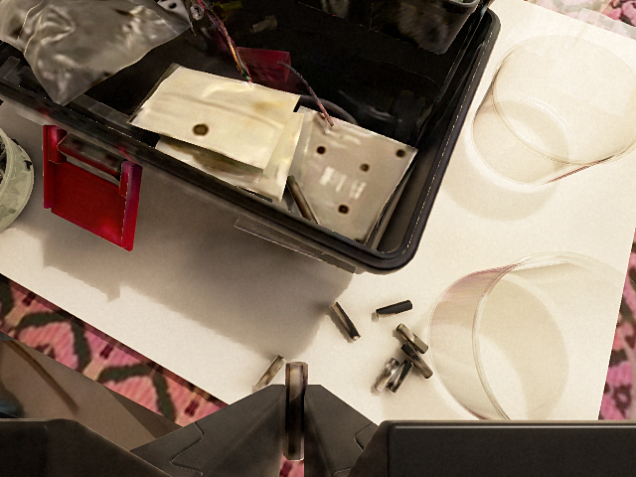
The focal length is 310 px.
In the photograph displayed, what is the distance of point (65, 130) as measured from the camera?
15.3 cm

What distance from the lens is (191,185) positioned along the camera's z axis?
0.136m

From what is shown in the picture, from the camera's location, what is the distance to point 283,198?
171 mm

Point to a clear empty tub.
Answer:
[560, 109]

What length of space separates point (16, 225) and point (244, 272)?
165mm

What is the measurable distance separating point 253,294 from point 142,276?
0.076 metres

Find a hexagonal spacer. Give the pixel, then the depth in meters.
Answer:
[401,331], 0.189 meters

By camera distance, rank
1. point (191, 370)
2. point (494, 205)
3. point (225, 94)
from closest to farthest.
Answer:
1. point (225, 94)
2. point (191, 370)
3. point (494, 205)

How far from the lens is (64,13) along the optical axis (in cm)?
17.0

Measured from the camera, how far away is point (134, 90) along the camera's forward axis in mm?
205

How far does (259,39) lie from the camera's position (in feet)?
0.744

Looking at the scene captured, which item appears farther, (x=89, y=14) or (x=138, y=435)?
(x=138, y=435)

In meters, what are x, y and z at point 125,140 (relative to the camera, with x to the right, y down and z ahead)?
(-0.088, -0.045, 0.139)

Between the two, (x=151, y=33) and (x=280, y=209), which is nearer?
(x=280, y=209)

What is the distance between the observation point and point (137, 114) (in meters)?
0.162

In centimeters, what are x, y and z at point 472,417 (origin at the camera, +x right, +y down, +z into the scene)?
(9.2, 10.6, 18.1)

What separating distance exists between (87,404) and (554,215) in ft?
3.532

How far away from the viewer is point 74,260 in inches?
8.12

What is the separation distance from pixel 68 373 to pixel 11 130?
866 mm
